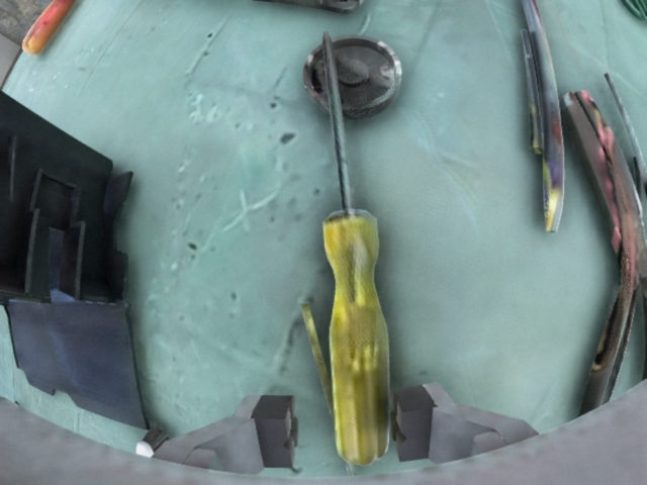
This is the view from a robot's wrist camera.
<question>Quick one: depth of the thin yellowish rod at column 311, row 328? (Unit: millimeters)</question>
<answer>97mm.</answer>
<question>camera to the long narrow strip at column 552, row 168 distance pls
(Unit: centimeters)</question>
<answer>8.4cm.</answer>
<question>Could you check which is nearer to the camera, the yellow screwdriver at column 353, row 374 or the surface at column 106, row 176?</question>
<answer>The yellow screwdriver at column 353, row 374.</answer>
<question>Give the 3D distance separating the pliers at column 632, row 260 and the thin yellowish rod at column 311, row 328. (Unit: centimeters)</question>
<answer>13.0cm.</answer>
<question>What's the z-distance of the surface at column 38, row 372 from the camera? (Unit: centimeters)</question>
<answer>11.9cm.</answer>
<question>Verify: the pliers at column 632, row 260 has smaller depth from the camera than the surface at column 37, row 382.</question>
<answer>Yes.</answer>
